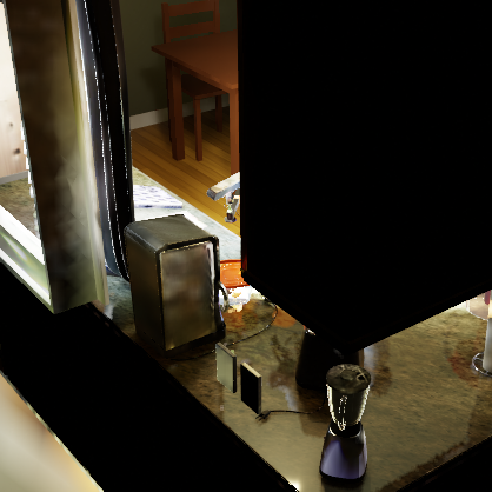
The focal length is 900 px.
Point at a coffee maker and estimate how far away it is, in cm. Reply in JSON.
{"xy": [187, 286], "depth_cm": 256.3}
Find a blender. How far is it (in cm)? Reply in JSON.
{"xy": [337, 458], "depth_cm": 219.4}
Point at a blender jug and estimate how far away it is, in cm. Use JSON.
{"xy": [353, 389], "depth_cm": 207.7}
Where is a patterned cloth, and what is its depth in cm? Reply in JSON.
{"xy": [152, 195], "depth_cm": 349.7}
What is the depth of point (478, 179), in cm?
182.4
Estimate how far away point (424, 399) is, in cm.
250.9
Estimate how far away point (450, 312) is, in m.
2.881
